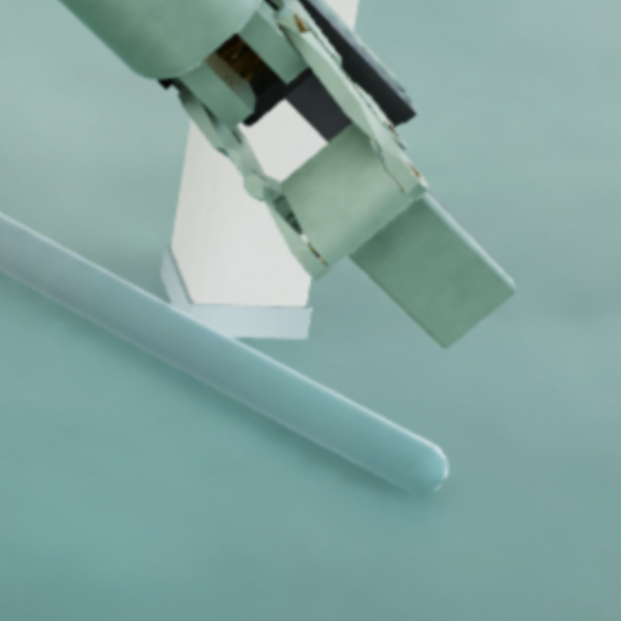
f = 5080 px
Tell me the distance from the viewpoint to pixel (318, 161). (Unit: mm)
approximately 1157 millimetres
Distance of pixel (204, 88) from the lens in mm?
approximately 1149 millimetres
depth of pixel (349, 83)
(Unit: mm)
approximately 1151 millimetres
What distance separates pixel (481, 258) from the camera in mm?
approximately 1180 millimetres
